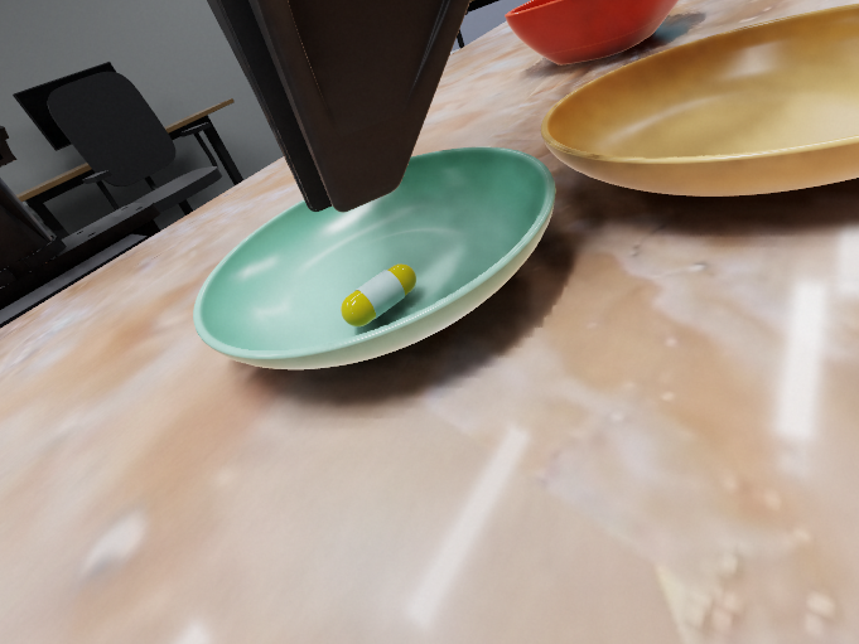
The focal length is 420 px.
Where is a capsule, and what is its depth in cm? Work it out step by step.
Location: (379, 289)
Endpoints: (344, 319), (413, 270)
Size in the image = √((413 - 344)² + (319 - 270)²) = 85 px
True size ≈ 2.1 cm
Distance = focal length · true size / size in the image = 420 · 2.1 / 85 = 10.4 cm
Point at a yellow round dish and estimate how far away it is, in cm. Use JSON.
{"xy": [700, 109], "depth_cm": 13.5}
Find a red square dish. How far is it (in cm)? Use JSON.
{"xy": [597, 30], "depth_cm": 22.3}
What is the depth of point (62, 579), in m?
0.079
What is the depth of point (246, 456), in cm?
8.8
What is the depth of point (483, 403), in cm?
7.7
